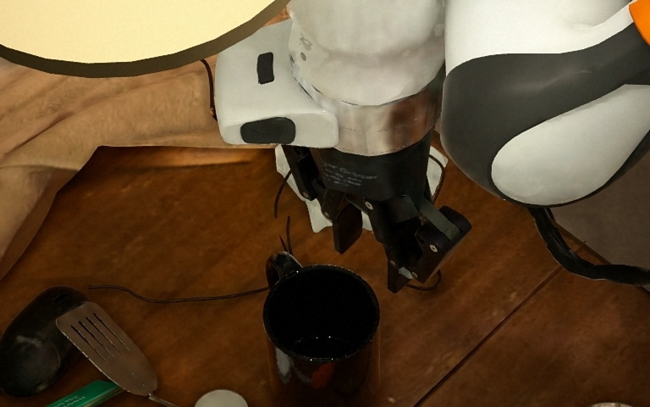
The scene depth at pixel <212, 264> is 4.3 feet.
Along the camera's viewing axis, the slotted spatula at <129, 357> is 4.1 feet out.
In this image, the depth of the black cup at <333, 321> is roughly 4.1 feet.
Pixel <228, 280> is at a depth of 4.3 feet.
Looking through the camera, pixel <245, 358> is about 4.2 feet away.
Seen from the camera, pixel <426, 223> lies at a depth of 3.3 feet.
In this image, the depth of pixel <393, 324> is roughly 4.2 feet.
